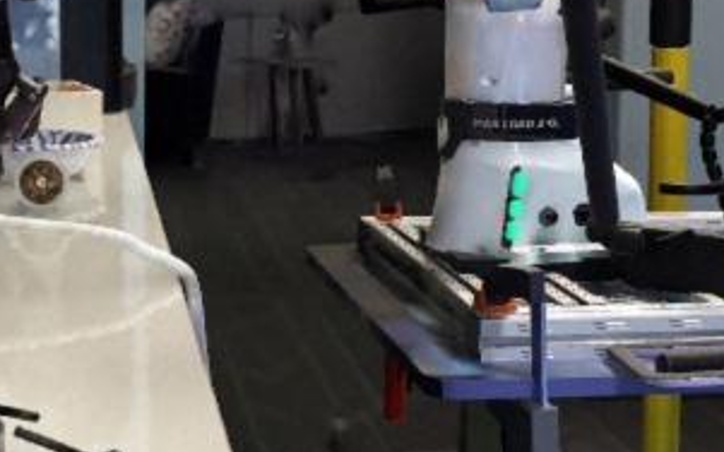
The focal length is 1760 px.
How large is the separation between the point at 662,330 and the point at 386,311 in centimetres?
26.9

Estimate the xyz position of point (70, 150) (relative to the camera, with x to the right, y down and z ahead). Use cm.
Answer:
(-28.7, -7.4, 171.5)

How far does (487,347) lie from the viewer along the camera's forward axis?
1.403 meters

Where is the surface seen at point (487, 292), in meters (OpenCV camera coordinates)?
(0.099, 0.052, 1.405)

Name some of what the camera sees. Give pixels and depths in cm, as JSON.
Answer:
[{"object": "white coffee pod", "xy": [54, 181], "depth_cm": 154.5}]

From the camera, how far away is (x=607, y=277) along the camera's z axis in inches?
62.60

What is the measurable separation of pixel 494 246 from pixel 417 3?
649 millimetres

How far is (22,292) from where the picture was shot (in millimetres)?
1219

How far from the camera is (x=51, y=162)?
154.6cm

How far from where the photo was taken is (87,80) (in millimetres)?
2243

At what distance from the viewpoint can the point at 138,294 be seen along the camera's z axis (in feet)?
4.003

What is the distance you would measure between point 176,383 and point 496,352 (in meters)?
0.459

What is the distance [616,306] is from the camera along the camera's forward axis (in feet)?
4.765

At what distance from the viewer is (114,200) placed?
1.605 meters
